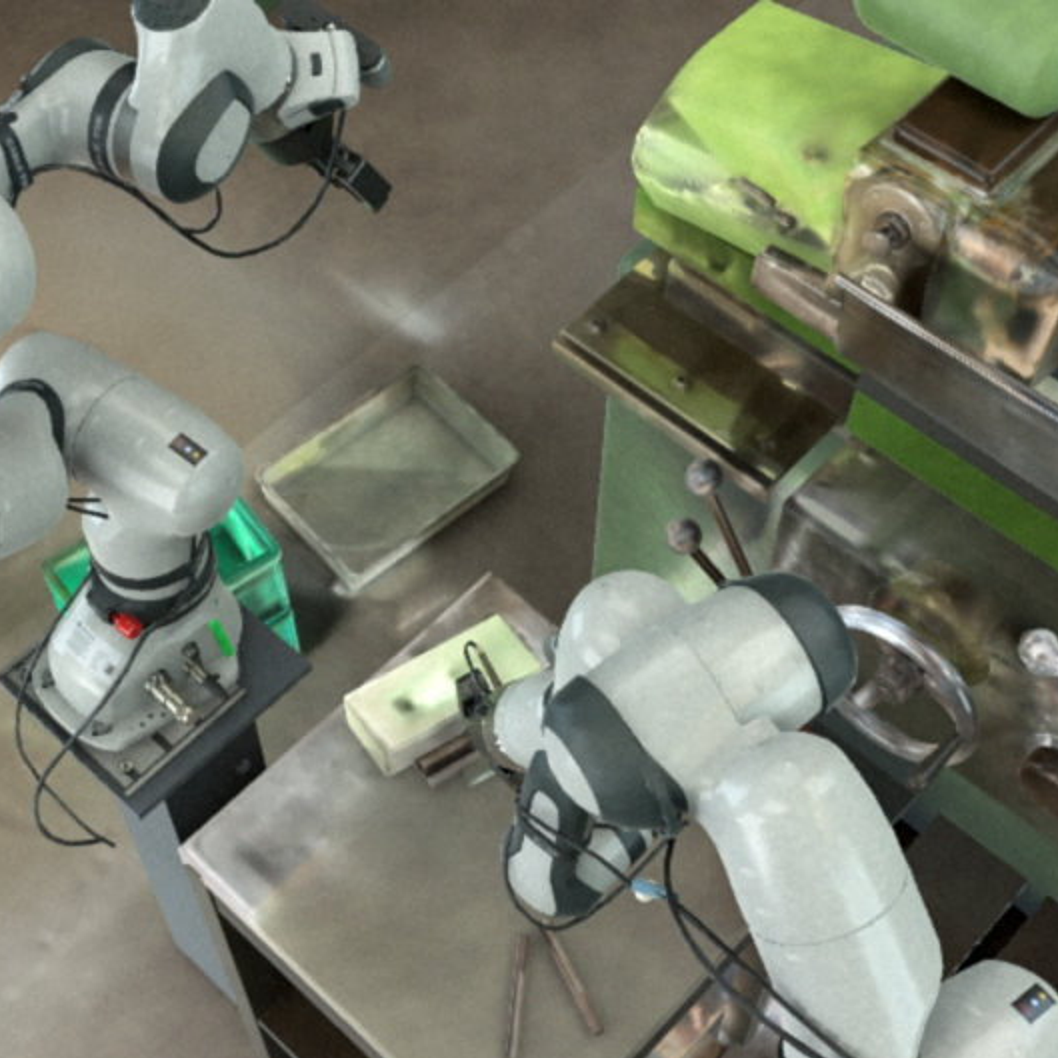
### Is the shallow rectangular tray seen at [421, 473] small enough across to fit a 0.48 ft opening?
No

### From the camera's point of view, is the machinery seen at [1021, 273] or the ball lever seen at [707, 477] farther away?
The ball lever is more distant.

